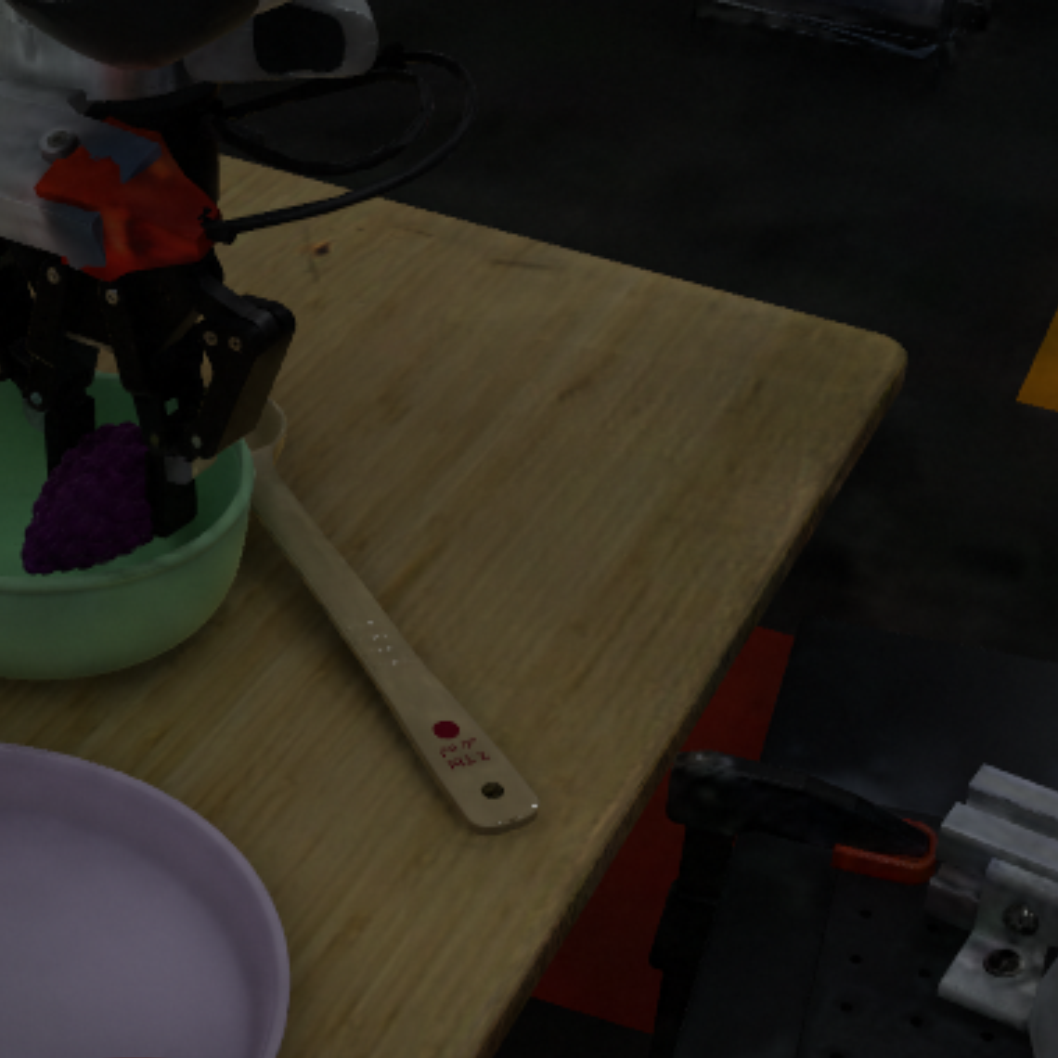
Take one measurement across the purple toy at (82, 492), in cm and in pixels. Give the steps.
Physical size ~ 5.0 cm
Edges: (79, 440), (88, 567)
Size in pixels = sqrt((88 - 79)**2 + (567 - 440)**2) = 127 px
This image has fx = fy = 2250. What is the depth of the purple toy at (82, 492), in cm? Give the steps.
Depth = focal length * physical size / size in pixels = 2250 * 5.0 / 127 = 88.6 cm
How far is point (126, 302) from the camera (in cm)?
78.7
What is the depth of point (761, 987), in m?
0.809
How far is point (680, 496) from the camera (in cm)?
100.6
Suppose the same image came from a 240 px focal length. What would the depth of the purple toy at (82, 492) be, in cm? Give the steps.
Depth = focal length * physical size / size in pixels = 240 * 5.0 / 127 = 9.4 cm
